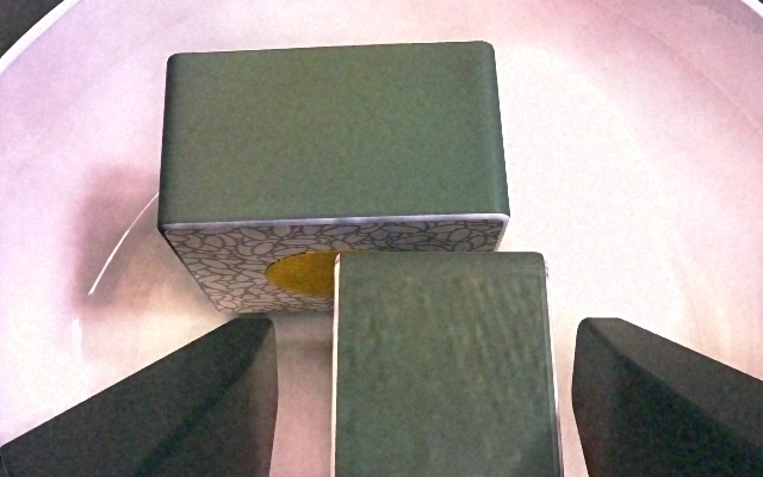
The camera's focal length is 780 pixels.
How far must the jaws travel forward to reach the level of pixel (718, 206), in mm? Answer: 31 mm
What's the distance from the claw tips to pixel (498, 74), in mm? Answer: 55 mm
How much distance separates the camera from pixel (711, 208), in mm? Answer: 112 mm
State the lateral offset of pixel (718, 206) with respect to the gripper tips. Report lengths in mm. Answer: right by 43 mm
